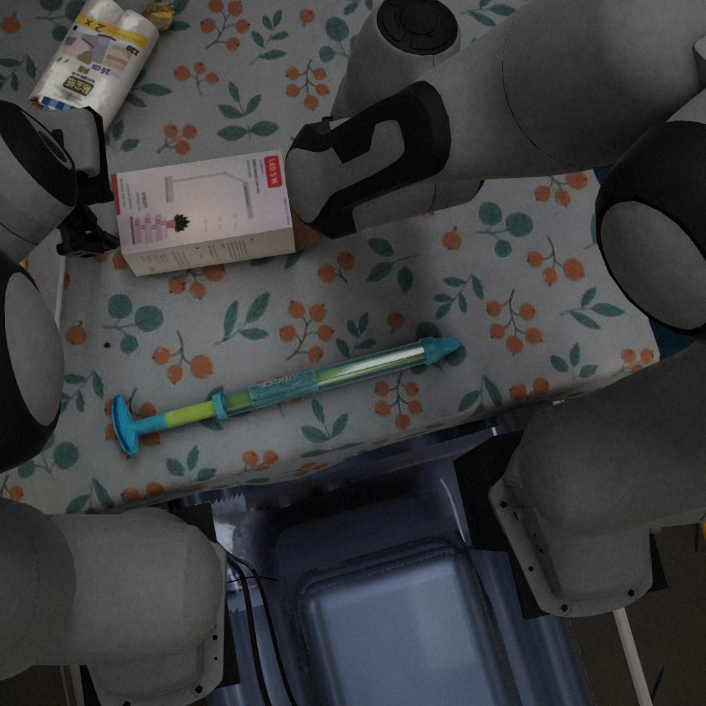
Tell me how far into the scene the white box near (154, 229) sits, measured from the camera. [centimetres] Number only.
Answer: 96.8
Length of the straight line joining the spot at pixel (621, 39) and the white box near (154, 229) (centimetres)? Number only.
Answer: 66.8
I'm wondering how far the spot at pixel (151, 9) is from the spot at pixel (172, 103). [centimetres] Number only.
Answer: 12.6
